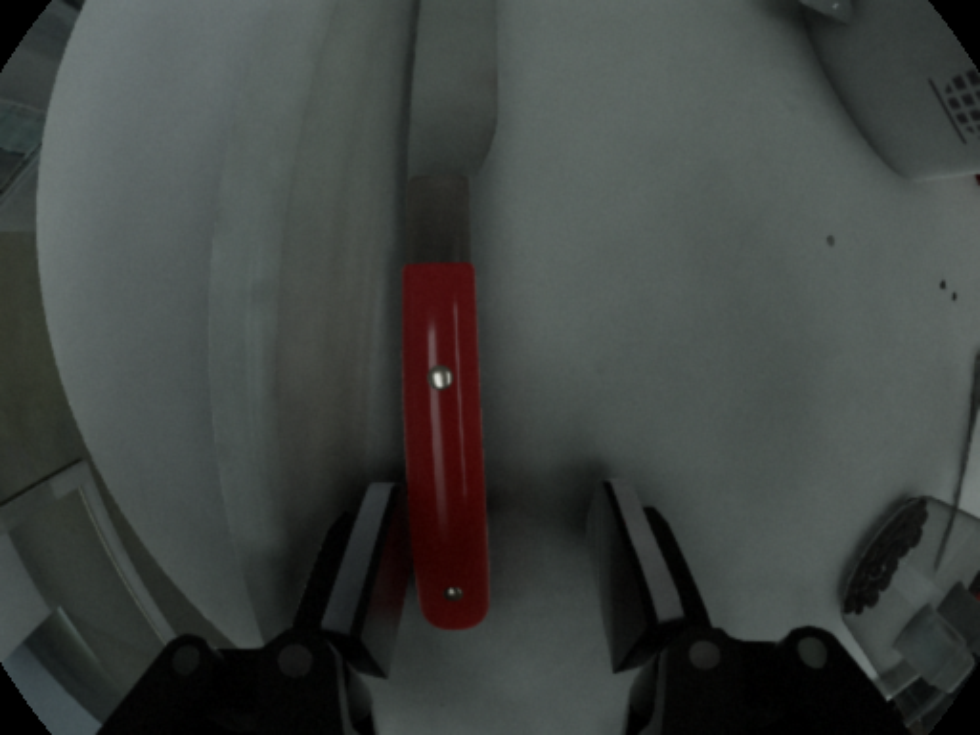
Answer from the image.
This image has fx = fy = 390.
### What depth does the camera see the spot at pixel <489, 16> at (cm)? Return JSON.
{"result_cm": 6.2}

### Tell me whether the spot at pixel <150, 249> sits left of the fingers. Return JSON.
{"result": true}

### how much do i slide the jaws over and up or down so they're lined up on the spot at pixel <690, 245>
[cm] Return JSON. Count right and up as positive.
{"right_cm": 4.1, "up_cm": 5.5}

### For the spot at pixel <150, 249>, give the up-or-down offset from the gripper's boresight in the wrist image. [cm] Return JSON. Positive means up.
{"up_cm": 5.9}

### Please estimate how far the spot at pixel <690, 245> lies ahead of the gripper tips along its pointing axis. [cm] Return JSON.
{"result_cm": 1.7}

